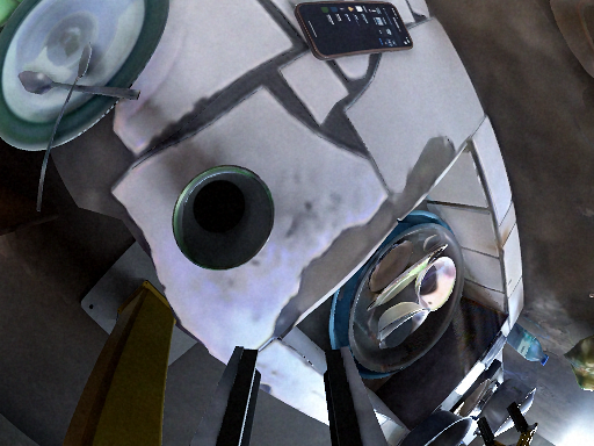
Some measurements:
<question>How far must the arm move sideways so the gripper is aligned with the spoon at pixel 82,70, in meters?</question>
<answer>0.215 meters left</answer>
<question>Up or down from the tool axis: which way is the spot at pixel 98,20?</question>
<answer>up</answer>
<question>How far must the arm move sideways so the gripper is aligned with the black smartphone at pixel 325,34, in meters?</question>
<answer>0.036 meters right</answer>
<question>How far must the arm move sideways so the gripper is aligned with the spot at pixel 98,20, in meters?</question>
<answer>0.219 meters left</answer>
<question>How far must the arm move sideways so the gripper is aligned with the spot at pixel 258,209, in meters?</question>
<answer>0.027 meters left</answer>
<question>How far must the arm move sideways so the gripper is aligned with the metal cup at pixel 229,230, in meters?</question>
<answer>0.064 meters left</answer>
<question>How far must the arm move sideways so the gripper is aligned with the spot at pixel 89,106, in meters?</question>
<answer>0.196 meters left</answer>
